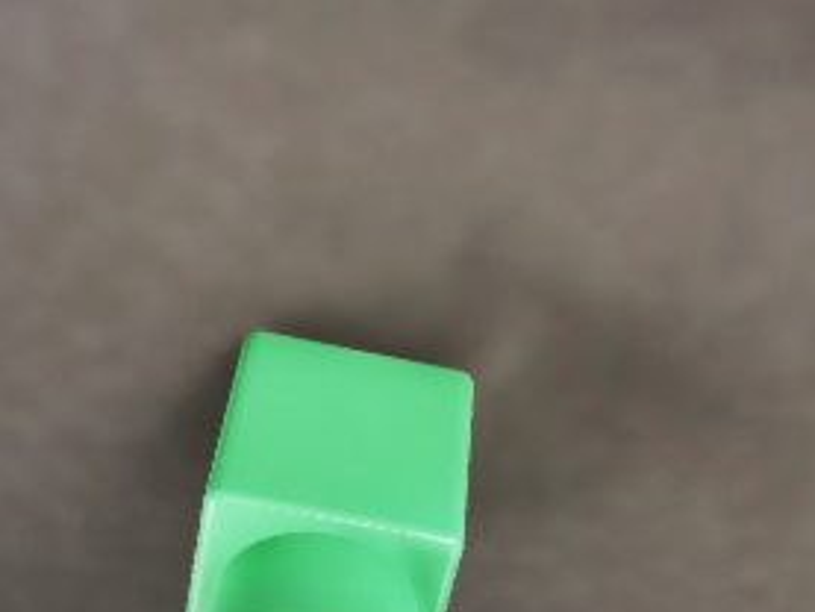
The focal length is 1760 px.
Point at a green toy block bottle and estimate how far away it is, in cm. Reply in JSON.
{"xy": [278, 598], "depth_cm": 19.9}
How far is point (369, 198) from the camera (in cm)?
22.1
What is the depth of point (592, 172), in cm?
21.8
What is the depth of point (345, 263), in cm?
22.7
